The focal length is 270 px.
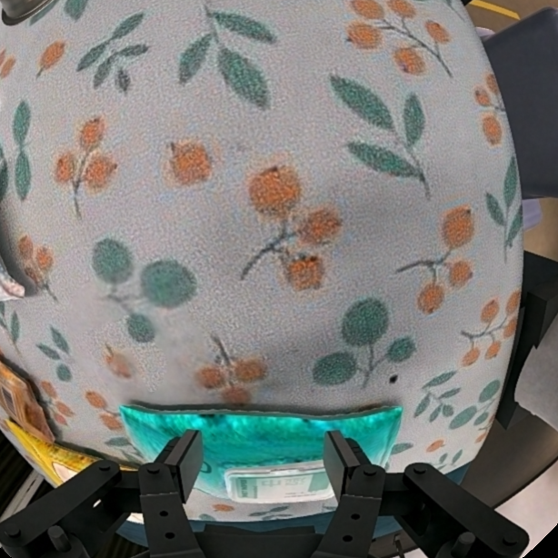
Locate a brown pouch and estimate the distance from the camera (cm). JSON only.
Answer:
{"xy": [13, 401], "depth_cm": 15.2}

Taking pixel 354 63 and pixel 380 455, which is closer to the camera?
pixel 354 63

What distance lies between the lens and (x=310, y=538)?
0.049m

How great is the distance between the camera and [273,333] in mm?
165

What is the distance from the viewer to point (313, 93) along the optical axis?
0.398 feet

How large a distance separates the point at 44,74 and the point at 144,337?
0.207 m

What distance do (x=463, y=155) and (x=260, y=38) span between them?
14.4 centimetres

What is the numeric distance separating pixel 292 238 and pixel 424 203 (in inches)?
3.34

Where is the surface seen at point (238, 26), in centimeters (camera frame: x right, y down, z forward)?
(-2.1, -14.3, 10.5)

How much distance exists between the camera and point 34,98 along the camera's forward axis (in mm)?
103

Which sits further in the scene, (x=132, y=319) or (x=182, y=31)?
(x=132, y=319)

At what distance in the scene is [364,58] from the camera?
114mm

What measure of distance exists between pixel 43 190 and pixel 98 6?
0.140m

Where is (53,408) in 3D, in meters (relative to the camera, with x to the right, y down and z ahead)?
(-0.231, 0.142, 0.190)

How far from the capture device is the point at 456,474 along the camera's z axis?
0.268 m

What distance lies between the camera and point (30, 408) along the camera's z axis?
0.537ft

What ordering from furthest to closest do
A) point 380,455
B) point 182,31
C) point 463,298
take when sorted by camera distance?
1. point 380,455
2. point 463,298
3. point 182,31

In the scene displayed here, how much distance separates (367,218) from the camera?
5.70 inches
